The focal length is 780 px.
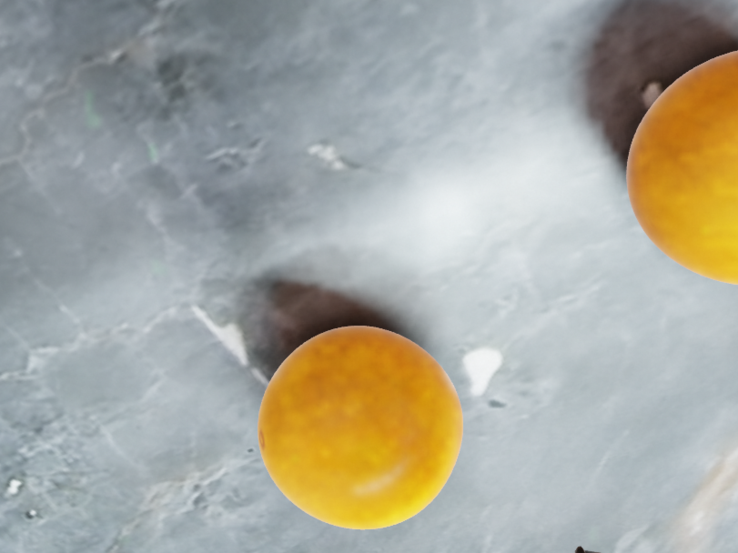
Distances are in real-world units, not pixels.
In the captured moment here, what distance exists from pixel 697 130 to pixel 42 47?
0.092 metres

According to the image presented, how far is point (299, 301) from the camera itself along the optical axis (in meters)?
0.137

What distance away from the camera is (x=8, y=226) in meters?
0.128

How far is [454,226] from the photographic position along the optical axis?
0.131 m

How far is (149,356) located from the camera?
0.143m

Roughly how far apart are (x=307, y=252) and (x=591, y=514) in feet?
0.280

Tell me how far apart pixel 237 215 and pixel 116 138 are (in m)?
0.023

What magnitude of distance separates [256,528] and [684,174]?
0.114 metres

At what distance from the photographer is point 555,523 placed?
16.8 cm

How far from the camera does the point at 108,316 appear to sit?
13.8 centimetres

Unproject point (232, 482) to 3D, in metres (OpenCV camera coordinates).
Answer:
(-0.028, 0.042, 0.160)

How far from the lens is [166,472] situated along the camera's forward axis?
0.518 ft

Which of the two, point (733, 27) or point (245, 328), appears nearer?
point (733, 27)

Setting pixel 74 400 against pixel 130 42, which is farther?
pixel 74 400

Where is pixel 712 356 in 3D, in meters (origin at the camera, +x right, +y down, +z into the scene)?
(0.063, 0.015, 0.146)

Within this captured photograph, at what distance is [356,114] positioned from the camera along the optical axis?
0.120 meters
